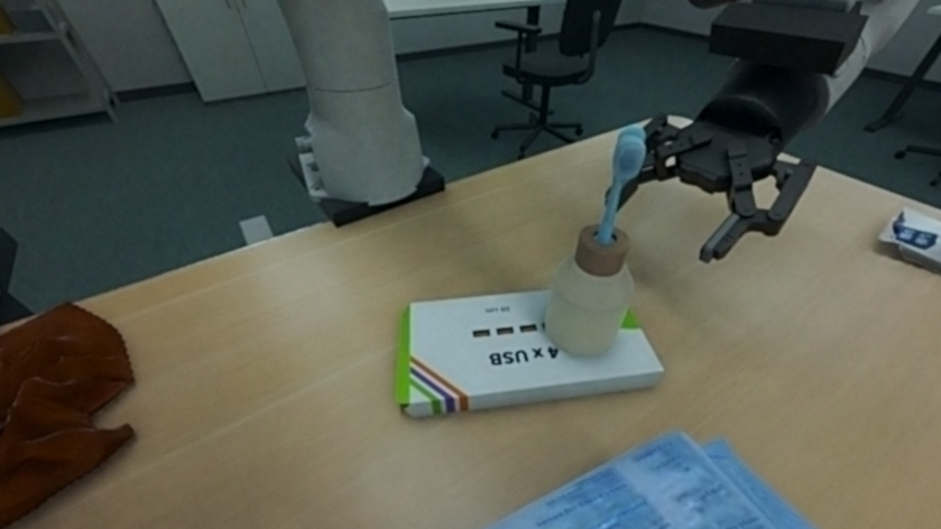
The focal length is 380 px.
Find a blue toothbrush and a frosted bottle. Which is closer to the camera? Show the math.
Blue toothbrush: pixel (626, 169), depth ≈ 21.7 cm
Frosted bottle: pixel (599, 316), depth ≈ 29.0 cm
Comparison: 21.7 < 29.0
Closer to the camera: blue toothbrush
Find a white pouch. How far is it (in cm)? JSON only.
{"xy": [930, 247], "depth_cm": 45.4}
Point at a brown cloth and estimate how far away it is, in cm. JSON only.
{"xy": [10, 467], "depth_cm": 25.2}
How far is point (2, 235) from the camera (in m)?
0.45
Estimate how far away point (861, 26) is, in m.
0.25
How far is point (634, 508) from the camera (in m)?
0.18
